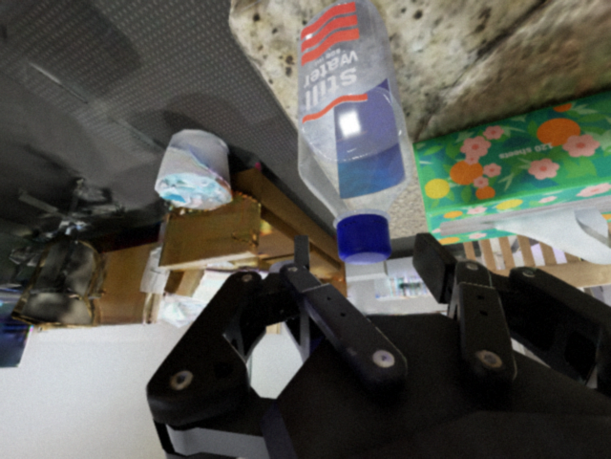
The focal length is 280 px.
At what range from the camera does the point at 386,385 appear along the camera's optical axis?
6.5 centimetres

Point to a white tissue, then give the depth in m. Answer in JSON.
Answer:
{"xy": [552, 229], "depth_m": 0.296}

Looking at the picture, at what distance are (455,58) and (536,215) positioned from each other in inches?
7.55

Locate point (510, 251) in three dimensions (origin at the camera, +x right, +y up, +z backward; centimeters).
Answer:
(57.2, -6.3, -79.5)

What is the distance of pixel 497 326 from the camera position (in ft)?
0.261

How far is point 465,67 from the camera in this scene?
0.250 meters

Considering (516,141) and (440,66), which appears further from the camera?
(516,141)

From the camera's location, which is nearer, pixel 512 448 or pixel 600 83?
pixel 512 448

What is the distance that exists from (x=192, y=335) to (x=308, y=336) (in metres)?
0.038

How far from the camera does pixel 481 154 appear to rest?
0.965ft

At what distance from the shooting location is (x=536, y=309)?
11.7cm

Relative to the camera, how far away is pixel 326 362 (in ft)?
0.255

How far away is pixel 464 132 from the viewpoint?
31.0 centimetres

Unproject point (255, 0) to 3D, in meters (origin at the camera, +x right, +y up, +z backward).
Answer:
(-0.035, 0.162, -0.201)

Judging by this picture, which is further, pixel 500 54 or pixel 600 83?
pixel 600 83

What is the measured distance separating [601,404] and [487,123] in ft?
1.011

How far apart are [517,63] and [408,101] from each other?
90mm

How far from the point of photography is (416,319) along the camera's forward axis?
0.308ft
